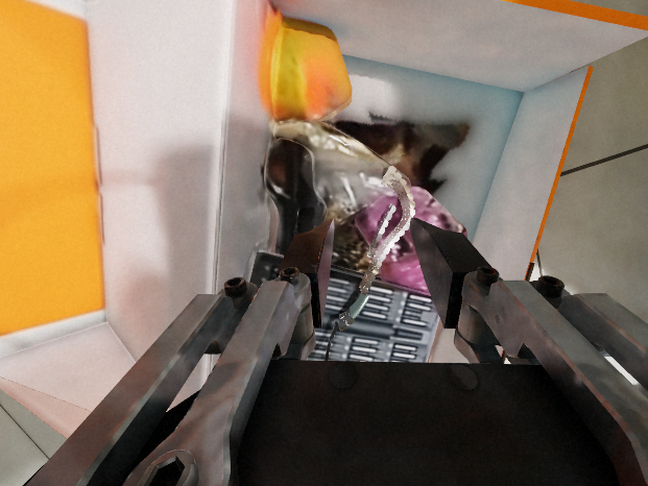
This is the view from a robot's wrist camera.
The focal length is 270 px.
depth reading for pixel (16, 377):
23.2 cm
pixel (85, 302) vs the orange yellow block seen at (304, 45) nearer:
The orange yellow block seen at (304, 45)
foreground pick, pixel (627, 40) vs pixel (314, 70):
Pixel (627, 40)
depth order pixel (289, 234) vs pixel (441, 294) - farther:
Pixel (289, 234)
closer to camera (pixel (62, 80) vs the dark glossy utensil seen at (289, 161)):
The dark glossy utensil seen at (289, 161)
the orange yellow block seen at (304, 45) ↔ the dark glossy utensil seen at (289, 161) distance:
6.6 cm
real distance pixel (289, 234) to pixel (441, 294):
12.2 cm
